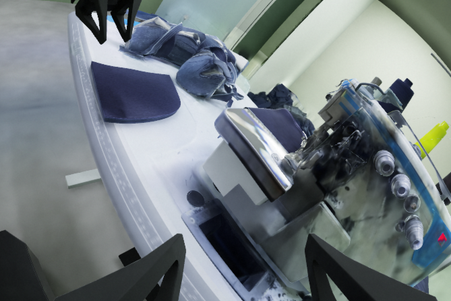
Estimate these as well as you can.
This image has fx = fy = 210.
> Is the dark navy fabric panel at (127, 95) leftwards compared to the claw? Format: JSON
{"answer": true}
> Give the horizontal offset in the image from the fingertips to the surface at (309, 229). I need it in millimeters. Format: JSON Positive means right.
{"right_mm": 75}
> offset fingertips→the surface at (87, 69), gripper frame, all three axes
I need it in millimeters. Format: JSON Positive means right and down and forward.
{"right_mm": -278, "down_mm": -129, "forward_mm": 224}
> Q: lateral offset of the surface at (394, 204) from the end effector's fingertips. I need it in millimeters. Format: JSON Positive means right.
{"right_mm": 171}
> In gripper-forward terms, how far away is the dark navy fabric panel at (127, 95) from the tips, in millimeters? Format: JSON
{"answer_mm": 217}
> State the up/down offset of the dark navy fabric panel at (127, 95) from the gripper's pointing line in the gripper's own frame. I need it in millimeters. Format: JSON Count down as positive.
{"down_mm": -71}
